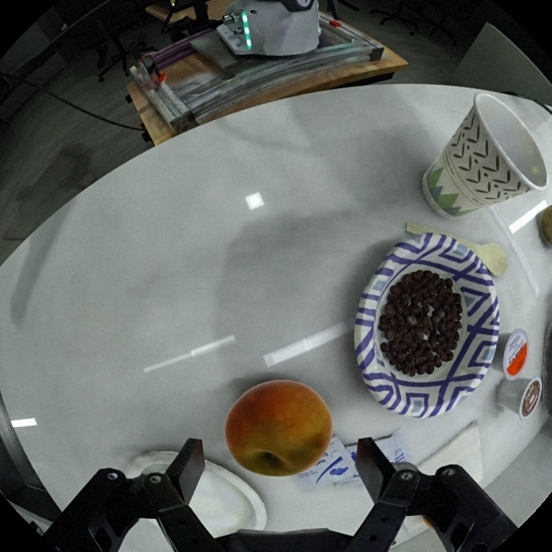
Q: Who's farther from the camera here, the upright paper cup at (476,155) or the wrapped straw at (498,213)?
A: the wrapped straw
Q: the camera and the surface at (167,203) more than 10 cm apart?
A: yes
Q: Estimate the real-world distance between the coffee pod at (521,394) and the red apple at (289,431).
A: approximately 24.9 cm
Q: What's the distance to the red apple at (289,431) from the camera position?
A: approximately 11.9 cm
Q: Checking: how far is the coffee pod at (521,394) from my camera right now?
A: approximately 13.3 cm
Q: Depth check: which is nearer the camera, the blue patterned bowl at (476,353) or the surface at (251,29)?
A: the blue patterned bowl at (476,353)
